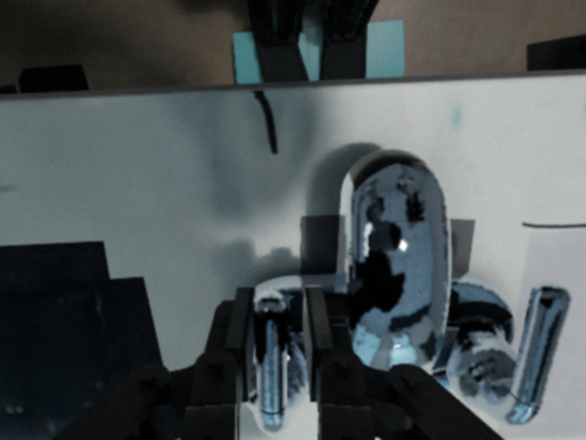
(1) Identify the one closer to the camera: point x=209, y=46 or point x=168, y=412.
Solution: Point x=168, y=412.
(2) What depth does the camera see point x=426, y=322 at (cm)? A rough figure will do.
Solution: 16 cm.
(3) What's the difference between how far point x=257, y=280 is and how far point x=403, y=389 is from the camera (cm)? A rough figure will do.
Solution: 10 cm.
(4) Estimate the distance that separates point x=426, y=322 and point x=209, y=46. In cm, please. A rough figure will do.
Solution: 81 cm.
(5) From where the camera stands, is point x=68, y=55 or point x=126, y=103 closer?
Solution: Point x=126, y=103.
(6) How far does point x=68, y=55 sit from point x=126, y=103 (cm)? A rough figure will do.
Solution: 81 cm.
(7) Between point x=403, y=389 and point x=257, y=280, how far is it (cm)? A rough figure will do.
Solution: 11 cm.
